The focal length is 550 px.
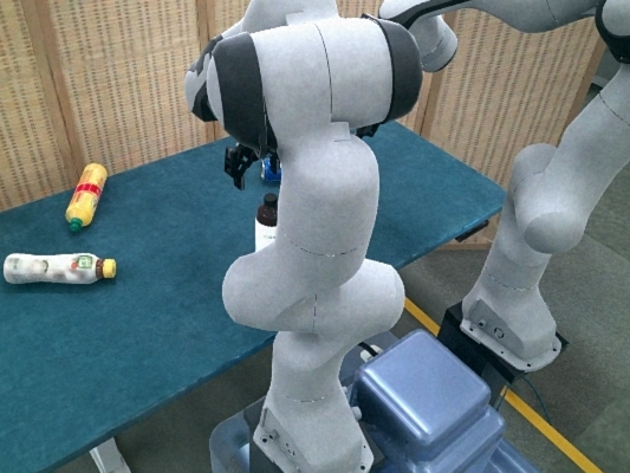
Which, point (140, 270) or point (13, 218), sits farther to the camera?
point (13, 218)

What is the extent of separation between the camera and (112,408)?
1.01 meters

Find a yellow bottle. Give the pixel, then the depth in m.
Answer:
[85, 195], 1.372 m

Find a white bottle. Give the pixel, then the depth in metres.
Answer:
(84, 267), 1.188 metres

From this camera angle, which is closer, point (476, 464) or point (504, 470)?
point (476, 464)

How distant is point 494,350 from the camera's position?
114.1cm

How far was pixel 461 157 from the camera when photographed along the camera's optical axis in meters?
2.14

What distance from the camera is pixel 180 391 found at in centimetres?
105.6

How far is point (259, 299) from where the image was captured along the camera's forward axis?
71.7cm

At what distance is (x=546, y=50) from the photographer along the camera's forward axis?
1.88 m

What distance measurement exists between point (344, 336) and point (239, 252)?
0.63m

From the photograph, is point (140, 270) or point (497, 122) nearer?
point (140, 270)

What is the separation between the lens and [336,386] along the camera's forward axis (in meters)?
0.90

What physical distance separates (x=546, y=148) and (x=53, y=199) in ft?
3.90

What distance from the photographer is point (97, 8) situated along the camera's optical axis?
60.76 inches

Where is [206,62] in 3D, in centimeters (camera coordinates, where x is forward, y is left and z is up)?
(76.3, 15.0, 24.1)

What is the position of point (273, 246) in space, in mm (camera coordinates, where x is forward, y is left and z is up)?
(679, 51, -12)

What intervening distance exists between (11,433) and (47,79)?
3.321 ft

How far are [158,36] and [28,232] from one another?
733mm
